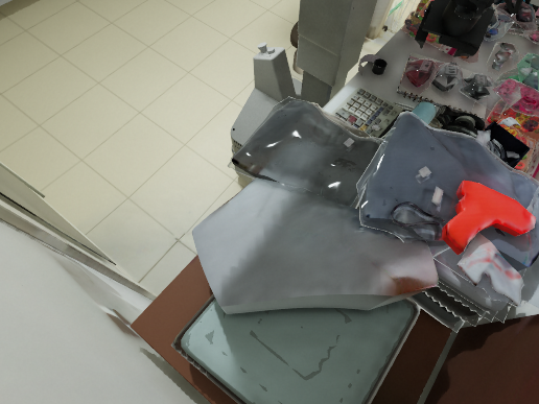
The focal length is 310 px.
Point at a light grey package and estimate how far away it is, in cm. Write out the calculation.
Location: (301, 250)
Edge pixels: (195, 247), (424, 240)
Size in the image = √((424 - 195)² + (247 - 240)²) = 229 px
Real size ≈ 32.5 cm
Distance from the camera = focal length · real size / size in the image = 310 · 32.5 / 229 = 44.0 cm
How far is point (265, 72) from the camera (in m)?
1.237
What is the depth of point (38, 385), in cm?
22.8
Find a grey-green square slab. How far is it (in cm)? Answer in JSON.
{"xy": [286, 370], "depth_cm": 42.9}
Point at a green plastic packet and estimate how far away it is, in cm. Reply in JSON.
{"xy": [531, 76], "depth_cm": 74.5}
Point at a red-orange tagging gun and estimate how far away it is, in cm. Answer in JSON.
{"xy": [514, 218], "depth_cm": 40.8}
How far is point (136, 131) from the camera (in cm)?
181.4
